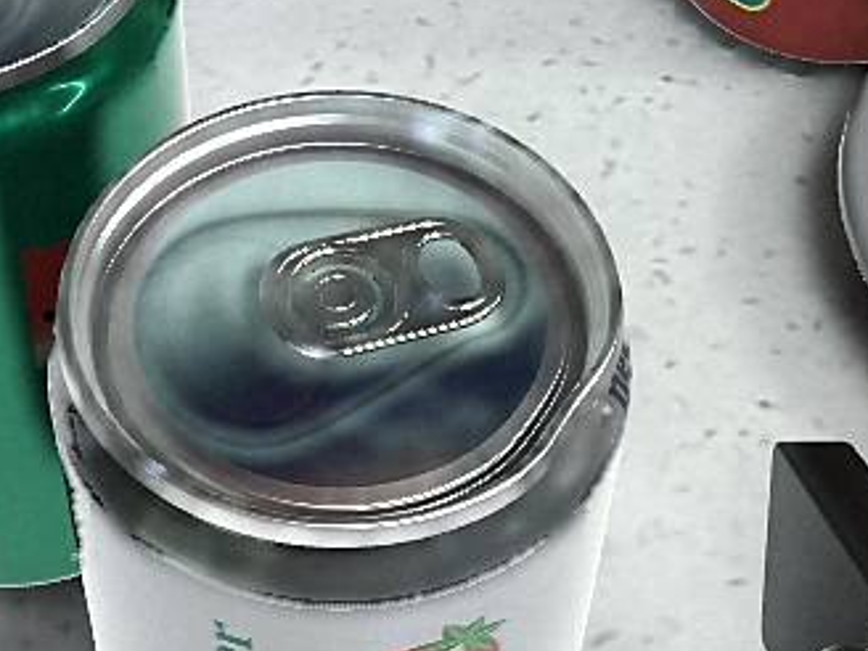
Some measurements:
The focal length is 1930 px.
* **fingers-to-spot at pixel (819, 117) vertical offset, tool frame:** up 0.5 inches
* **fingertip distance (the spot at pixel (848, 353)):** 5.3 inches
* **the spot at pixel (819, 117) lateral side vs the fingertips:** right
* **axial distance tip to the spot at pixel (819, 117):** 5.9 inches
